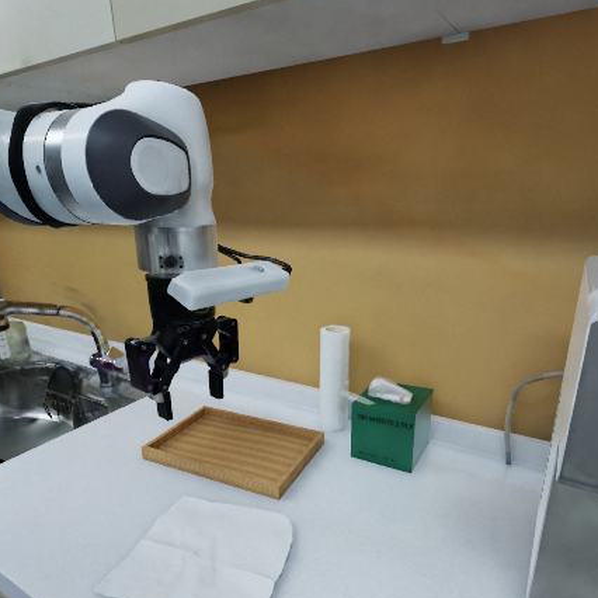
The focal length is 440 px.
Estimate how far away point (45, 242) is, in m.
1.401
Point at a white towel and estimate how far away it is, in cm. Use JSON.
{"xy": [211, 583], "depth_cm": 54.8}
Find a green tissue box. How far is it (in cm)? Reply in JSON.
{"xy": [406, 426], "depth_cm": 74.5}
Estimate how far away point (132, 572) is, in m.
0.564
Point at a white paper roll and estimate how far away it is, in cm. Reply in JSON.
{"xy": [339, 353], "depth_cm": 85.0}
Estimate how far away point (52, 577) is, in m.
0.567
